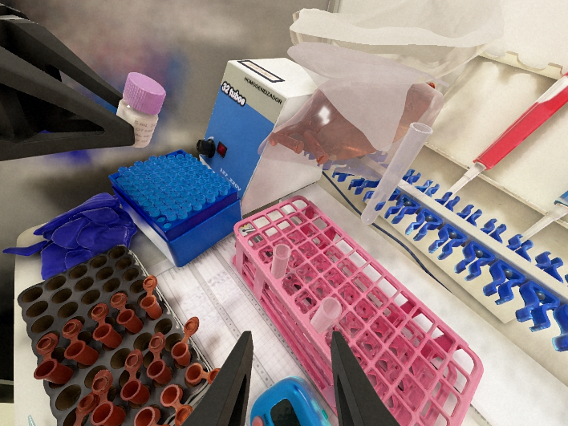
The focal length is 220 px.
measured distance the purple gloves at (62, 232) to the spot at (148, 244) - 8.1 cm.
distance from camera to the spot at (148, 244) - 29.5 cm.
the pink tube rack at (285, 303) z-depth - 19.6 cm.
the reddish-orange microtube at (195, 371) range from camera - 18.9 cm.
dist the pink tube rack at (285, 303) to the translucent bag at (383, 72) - 22.2 cm.
